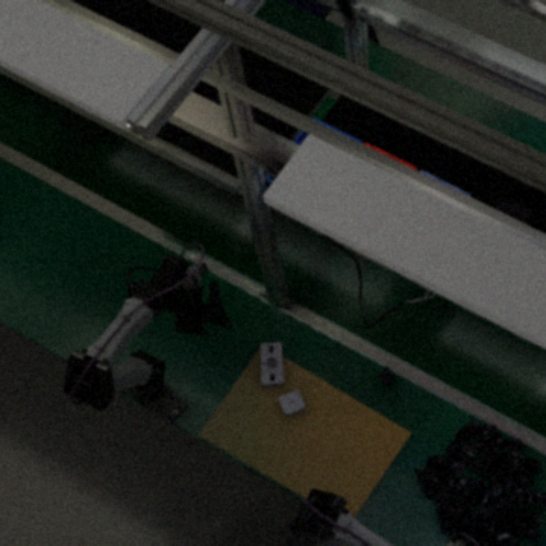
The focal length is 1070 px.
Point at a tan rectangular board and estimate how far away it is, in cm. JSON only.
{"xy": [299, 458], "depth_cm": 262.0}
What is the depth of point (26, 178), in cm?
299.6
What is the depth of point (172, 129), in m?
2.451
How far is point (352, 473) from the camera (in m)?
2.602
